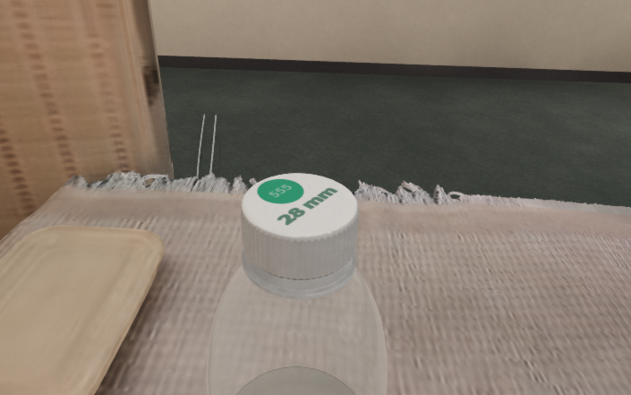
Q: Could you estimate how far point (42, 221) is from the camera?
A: ~44.3 cm.
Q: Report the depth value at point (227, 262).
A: ~41.2 cm.
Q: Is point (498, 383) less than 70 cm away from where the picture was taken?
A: Yes.
